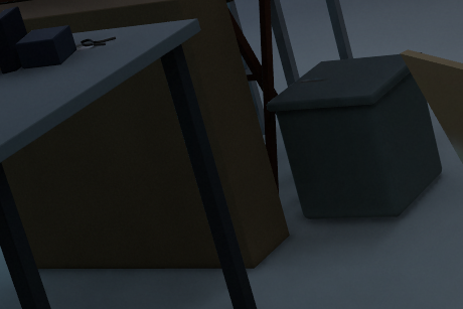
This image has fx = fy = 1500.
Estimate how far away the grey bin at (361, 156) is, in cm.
403.7
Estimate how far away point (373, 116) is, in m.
3.807
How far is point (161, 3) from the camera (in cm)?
363.6
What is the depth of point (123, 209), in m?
4.010
